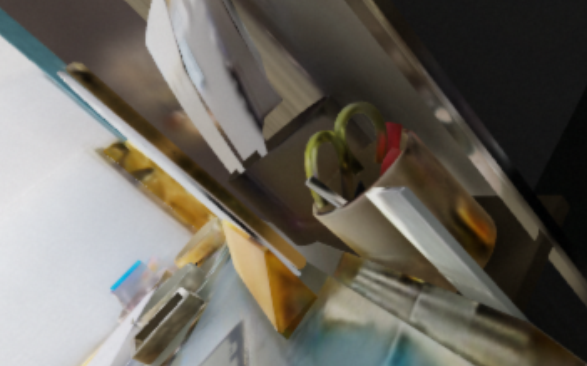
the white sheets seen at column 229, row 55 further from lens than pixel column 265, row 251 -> Yes
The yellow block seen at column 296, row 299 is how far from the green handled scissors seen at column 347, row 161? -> Approximately 3.4in
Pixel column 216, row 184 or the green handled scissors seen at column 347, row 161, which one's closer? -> The green handled scissors seen at column 347, row 161
